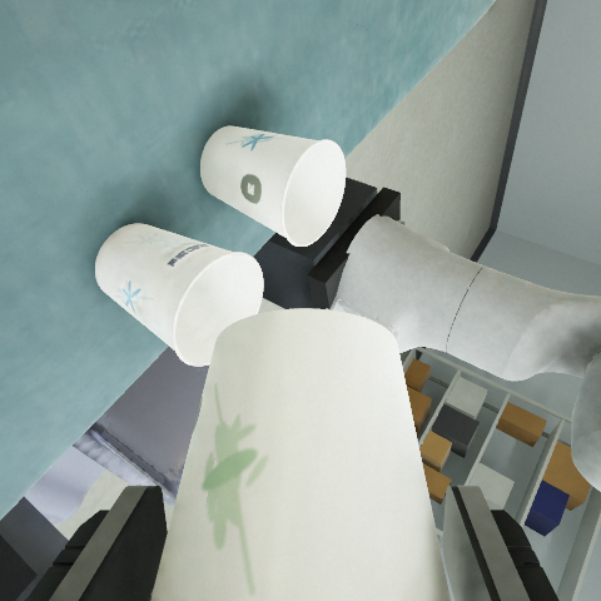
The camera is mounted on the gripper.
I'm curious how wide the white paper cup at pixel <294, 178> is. 59 millimeters.
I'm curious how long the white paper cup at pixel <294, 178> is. 99 millimeters.
